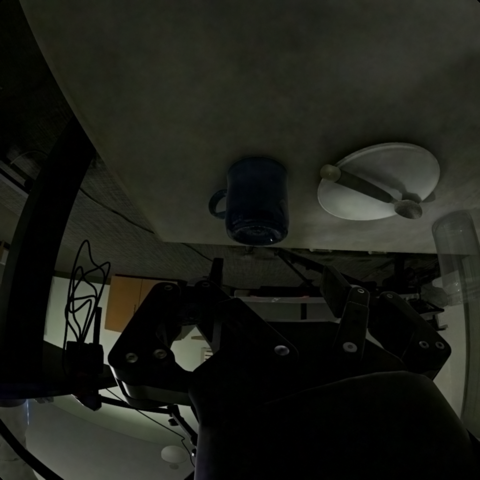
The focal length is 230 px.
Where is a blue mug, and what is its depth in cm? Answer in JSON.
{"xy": [263, 219], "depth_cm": 18.1}
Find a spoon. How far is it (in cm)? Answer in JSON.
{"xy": [330, 173], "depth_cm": 17.9}
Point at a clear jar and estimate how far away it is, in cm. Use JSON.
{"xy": [460, 284], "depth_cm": 21.8}
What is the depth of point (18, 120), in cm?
52.3
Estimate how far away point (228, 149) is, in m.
0.197
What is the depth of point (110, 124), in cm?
16.3
